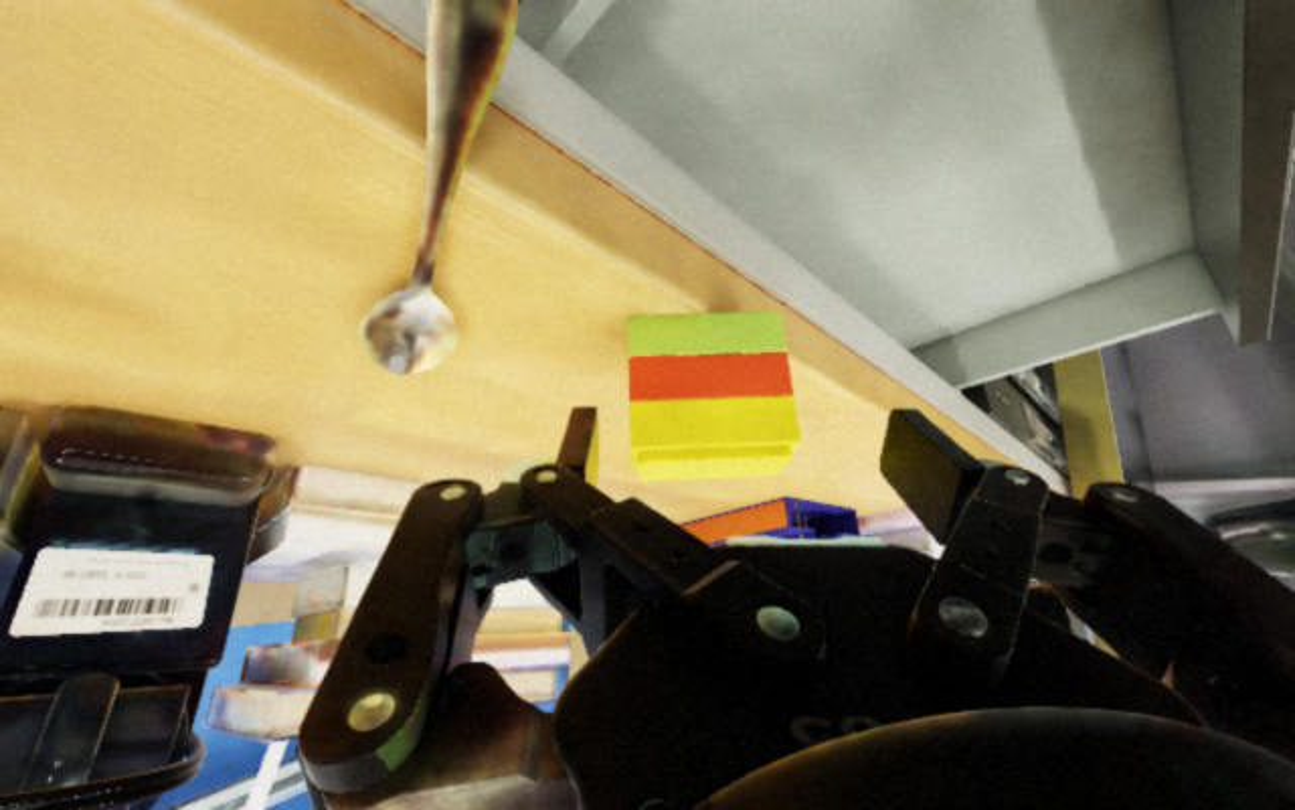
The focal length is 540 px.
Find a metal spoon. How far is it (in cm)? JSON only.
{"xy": [395, 325], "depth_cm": 21.7}
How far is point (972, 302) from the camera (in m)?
0.51
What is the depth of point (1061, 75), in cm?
30.2
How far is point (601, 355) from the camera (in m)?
0.26
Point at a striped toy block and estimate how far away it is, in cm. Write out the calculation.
Position in the image: (767, 373)
Endpoints: (629, 378), (791, 373)
Apparent size = sqrt((791 - 629)^2 + (378 - 373)^2) = 162 px
True size ≈ 6.4 cm
Distance = focal length * true size / apparent size = 540 * 6.4 / 162 = 21.3 cm
